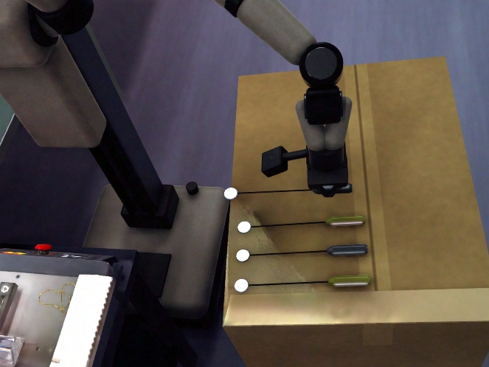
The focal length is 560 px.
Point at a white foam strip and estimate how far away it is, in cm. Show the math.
Pixel: (77, 363)
Opposite edges: (56, 345), (94, 357)
Size in the image = √((94 − 56)² + (357 − 345)²) = 40 px
True size ≈ 7.6 cm
Depth = focal length × true size ÷ size in the image = 560 × 7.6 ÷ 40 = 106.4 cm
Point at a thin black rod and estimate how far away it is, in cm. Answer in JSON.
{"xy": [233, 193], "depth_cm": 103.9}
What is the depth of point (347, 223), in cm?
100.7
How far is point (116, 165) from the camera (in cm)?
158.6
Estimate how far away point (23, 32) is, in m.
1.008
